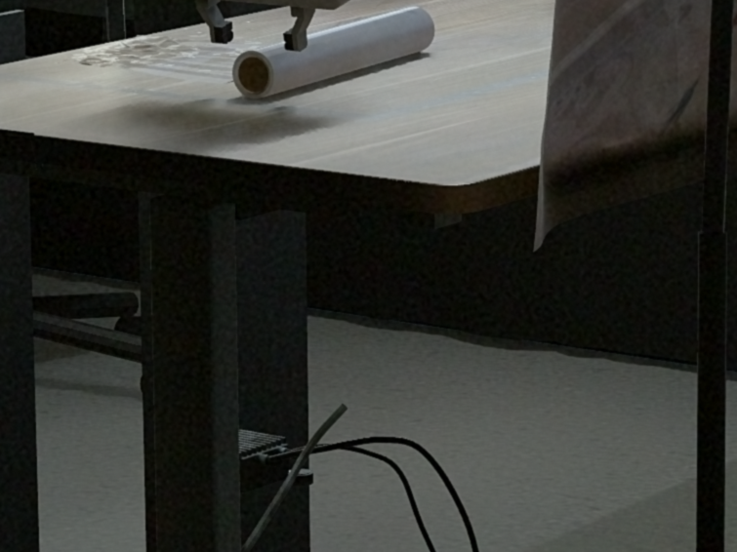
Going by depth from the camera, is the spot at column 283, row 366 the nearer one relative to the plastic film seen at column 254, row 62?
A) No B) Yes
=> A
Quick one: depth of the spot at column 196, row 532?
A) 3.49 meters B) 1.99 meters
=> A
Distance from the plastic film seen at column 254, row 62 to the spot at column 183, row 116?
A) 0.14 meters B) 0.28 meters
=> A
